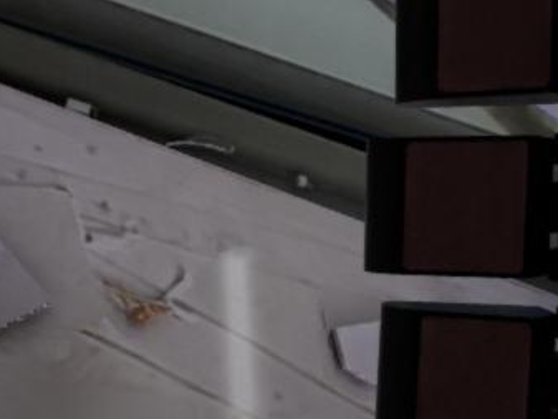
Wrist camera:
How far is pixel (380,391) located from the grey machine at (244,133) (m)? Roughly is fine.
0.20m
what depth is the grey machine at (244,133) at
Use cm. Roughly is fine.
33cm
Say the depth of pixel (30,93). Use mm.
296mm
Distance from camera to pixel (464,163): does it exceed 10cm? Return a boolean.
true
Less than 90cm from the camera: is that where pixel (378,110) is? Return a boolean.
true
